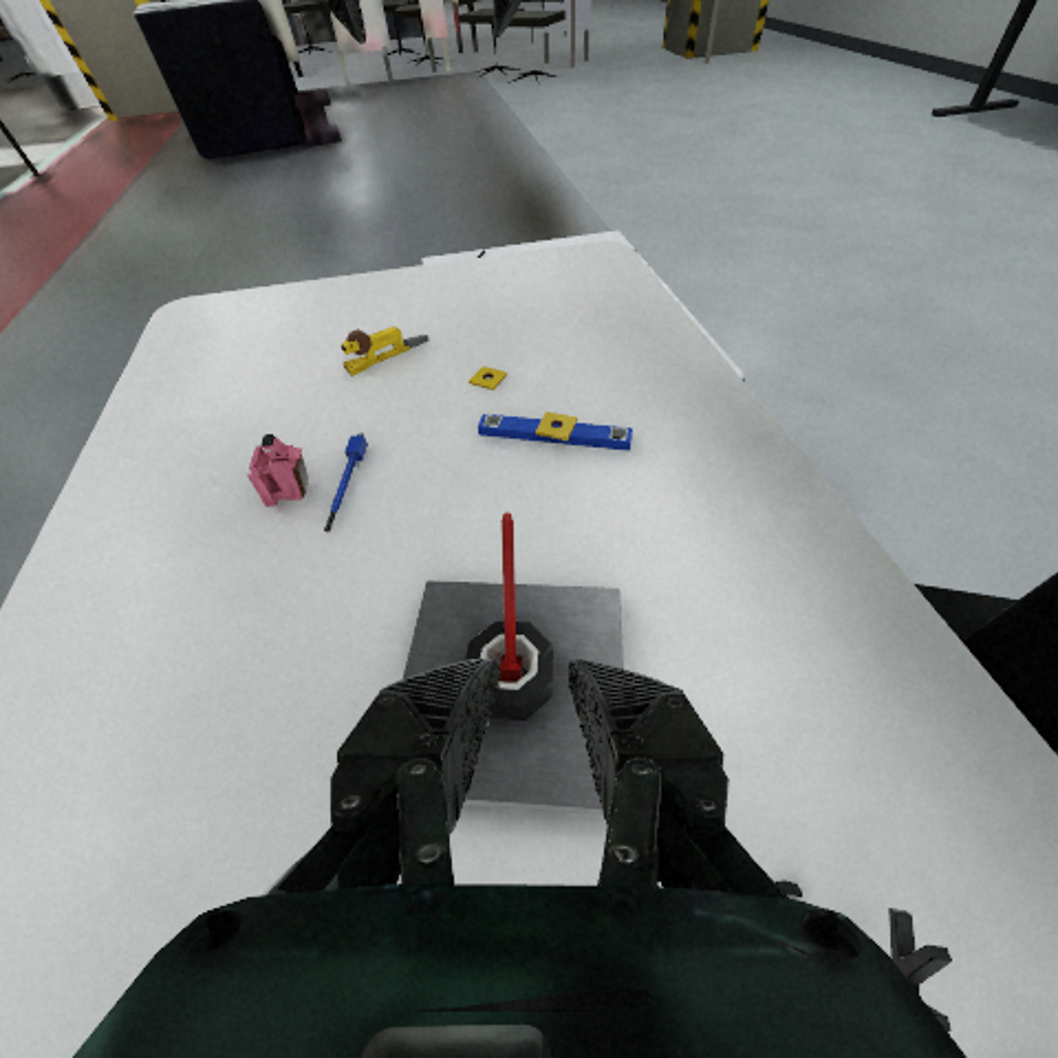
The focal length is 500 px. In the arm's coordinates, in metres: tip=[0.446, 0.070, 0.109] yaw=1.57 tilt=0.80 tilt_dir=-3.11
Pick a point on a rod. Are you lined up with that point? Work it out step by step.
Rod: at (510, 655)
Where the gripper would land if it went straight down: (541, 738)
Gap right in the picture ≈ -0.016 m
Gap up in the picture ≈ 0.037 m
Picture right, in the arm's axes = (cos(yaw), sin(yaw)) = (cos(1.57), sin(1.57)) = (0.001, 1.000)
Picture up, in the arm's axes = (-sin(yaw), cos(yaw)) = (-1.000, 0.001)
Move = gap right * picture right + gap up * picture up = -0.016 * (0.001, 1.000) + 0.037 * (-1.000, 0.001) = (-0.037, -0.016) m
Target = tip + move = (0.446, 0.070) + (-0.037, -0.016) = (0.409, 0.054) m
Distance to move = sqrt((-0.037)^2 + (-0.016)^2) = 0.040 m
Lined up (within 0.02 m)? 0.040 >= 0.02, so no
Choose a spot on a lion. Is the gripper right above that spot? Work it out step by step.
Lion: at (351, 366)
Where the gripper would land if it went straight down: (541, 738)
Gap right in the picture ≈ -0.186 m
Gap up in the picture ≈ 0.357 m
Picture right, in the arm's axes = (cos(yaw), sin(yaw)) = (cos(1.57), sin(1.57)) = (0.001, 1.000)
Picture up, in the arm's axes = (-sin(yaw), cos(yaw)) = (-1.000, 0.001)
Move = gap right * picture right + gap up * picture up = -0.186 * (0.001, 1.000) + 0.357 * (-1.000, 0.001) = (-0.357, -0.186) m
Target = tip + move = (0.446, 0.070) + (-0.357, -0.186) = (0.089, -0.116) m
Distance to move = sqrt((-0.357)^2 + (-0.186)^2) = 0.403 m
Lined up (within 0.02 m)? 0.403 >= 0.02, so no
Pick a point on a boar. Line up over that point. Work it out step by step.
Boar: at (278, 466)
Where the gripper would land if it went straight down: (541, 738)
Gap right in the picture ≈ -0.189 m
Gap up in the picture ≈ 0.186 m
Picture right, in the arm's axes = (cos(yaw), sin(yaw)) = (cos(1.57), sin(1.57)) = (0.001, 1.000)
Picture up, in the arm's axes = (-sin(yaw), cos(yaw)) = (-1.000, 0.001)
Move = gap right * picture right + gap up * picture up = -0.189 * (0.001, 1.000) + 0.186 * (-1.000, 0.001) = (-0.186, -0.189) m
Target = tip + move = (0.446, 0.070) + (-0.186, -0.189) = (0.260, -0.119) m
Distance to move = sqrt((-0.186)^2 + (-0.189)^2) = 0.265 m
Lined up already (within 0.02 m)? 0.265 >= 0.02, so no
